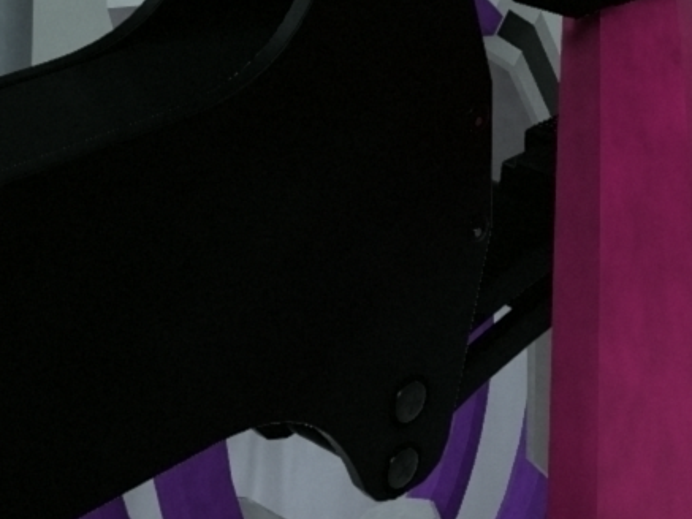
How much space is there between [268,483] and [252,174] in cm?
75.5

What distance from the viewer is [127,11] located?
0.54 meters

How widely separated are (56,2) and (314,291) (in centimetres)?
118.2

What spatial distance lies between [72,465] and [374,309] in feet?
0.15

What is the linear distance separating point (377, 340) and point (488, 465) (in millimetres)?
646

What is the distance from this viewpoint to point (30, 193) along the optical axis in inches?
6.32

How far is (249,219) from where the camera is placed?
0.600 feet

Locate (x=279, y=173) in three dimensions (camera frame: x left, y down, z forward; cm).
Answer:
(0.8, -1.0, 18.4)

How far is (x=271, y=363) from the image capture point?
193 millimetres

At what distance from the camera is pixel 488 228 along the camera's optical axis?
215mm

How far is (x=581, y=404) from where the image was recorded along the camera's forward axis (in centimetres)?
18.1

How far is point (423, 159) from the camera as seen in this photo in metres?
0.20

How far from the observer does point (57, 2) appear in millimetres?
1333

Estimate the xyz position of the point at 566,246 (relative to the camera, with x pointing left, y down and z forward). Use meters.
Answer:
(-0.027, -0.002, 0.196)

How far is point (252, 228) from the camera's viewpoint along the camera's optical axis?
184 millimetres

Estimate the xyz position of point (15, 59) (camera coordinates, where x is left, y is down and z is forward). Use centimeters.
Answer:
(14.3, -8.7, 70.9)

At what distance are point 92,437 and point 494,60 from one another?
0.47 m
